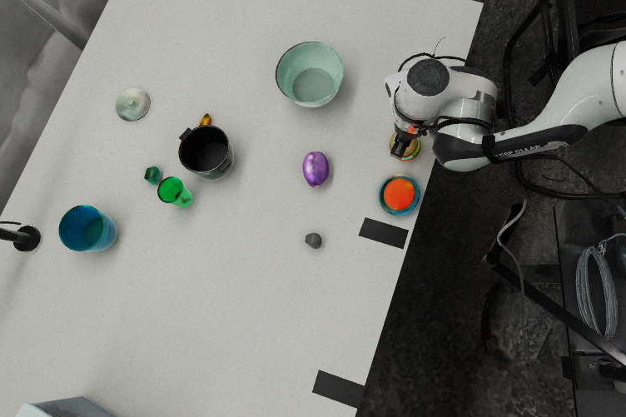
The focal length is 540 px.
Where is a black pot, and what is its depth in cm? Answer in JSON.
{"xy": [210, 153], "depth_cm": 132.4}
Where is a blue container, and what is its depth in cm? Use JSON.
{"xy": [95, 229], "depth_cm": 130.1}
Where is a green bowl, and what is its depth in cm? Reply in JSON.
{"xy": [307, 82], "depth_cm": 134.9}
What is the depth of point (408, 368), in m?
1.922
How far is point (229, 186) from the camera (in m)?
1.303
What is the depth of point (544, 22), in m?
1.669
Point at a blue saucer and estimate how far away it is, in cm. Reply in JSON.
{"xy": [403, 176], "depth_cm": 125.8}
